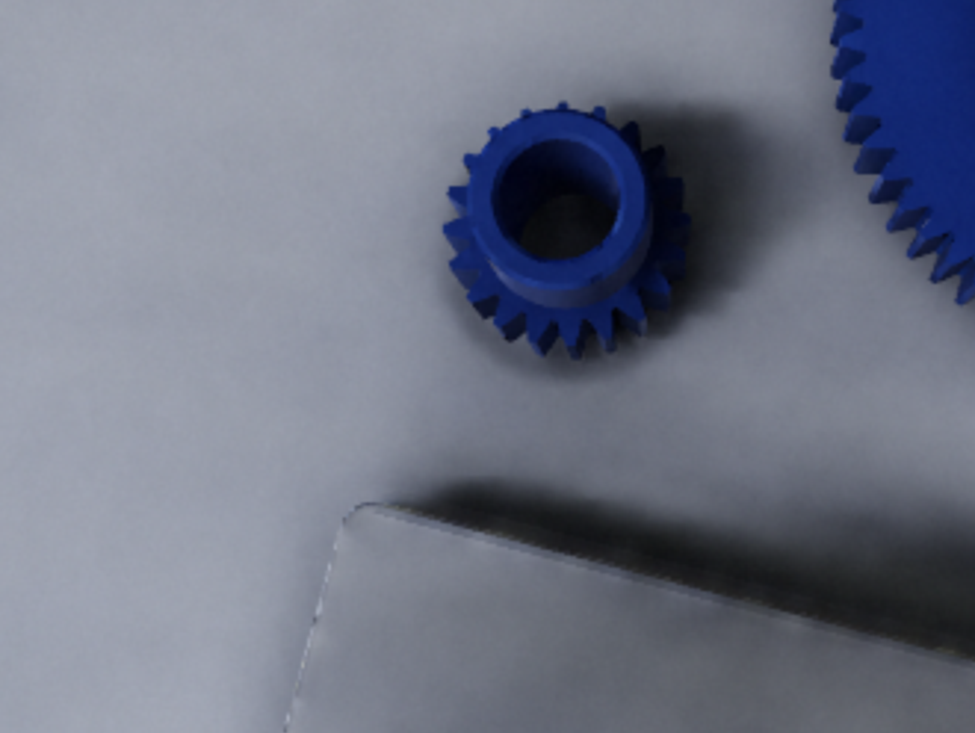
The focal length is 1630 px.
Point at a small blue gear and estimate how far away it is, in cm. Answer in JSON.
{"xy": [562, 288], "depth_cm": 13.7}
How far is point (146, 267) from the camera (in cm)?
15.7
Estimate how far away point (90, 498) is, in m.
0.156
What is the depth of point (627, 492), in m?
0.157
